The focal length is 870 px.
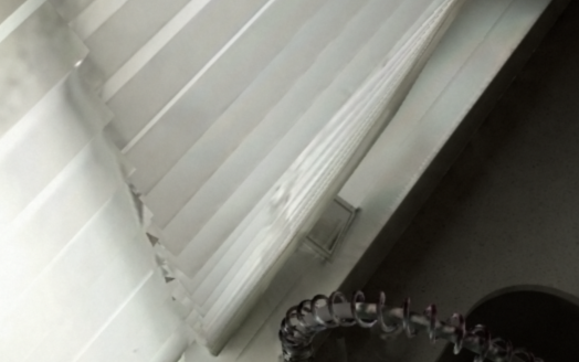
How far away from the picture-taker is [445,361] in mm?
1129

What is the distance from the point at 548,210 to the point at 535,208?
1.7 cm

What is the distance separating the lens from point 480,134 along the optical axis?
124.7 centimetres

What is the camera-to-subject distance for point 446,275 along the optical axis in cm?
112.3

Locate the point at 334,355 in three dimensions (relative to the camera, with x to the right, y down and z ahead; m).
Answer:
(0.056, 0.217, 1.070)

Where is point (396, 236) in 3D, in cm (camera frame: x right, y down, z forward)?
(14.1, 7.4, 115.0)

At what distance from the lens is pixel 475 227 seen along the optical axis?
116.0cm

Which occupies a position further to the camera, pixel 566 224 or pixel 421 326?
pixel 566 224

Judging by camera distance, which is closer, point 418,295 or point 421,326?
point 421,326

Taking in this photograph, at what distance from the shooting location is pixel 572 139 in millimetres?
1229

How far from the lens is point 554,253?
112.9 cm

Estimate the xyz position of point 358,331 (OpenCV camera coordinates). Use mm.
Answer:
(87, 189, 1087)

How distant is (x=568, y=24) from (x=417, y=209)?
415 mm

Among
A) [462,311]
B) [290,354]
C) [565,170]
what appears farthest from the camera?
[565,170]

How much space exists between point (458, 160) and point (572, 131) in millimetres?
168

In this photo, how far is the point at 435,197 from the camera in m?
1.192

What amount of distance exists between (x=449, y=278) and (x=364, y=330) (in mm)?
132

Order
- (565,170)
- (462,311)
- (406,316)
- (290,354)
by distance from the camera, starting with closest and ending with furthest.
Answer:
(406,316), (290,354), (462,311), (565,170)

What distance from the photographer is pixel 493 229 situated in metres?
1.157

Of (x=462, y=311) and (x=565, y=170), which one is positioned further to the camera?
(x=565, y=170)

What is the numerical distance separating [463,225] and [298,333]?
53.1 cm

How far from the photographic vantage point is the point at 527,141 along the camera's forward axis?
4.044ft

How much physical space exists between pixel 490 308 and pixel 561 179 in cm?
20.6
